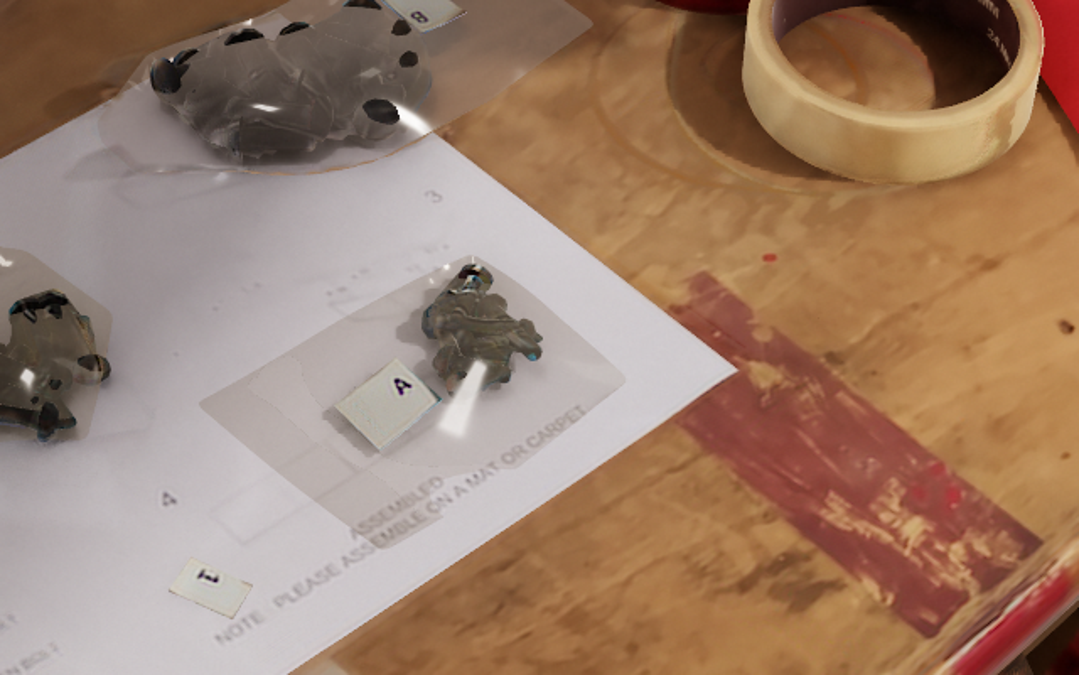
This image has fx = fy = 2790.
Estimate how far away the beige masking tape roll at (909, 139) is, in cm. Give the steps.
True size ~ 9.1 cm
Opposite edges: (745, 92), (1034, 92)
Size in the image = 1034 - 745 = 289 px
Depth = focal length * true size / size in the image = 2790 * 9.1 / 289 = 87.9 cm
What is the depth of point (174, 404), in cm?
80.3
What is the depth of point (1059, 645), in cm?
107.6
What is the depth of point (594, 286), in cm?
83.9
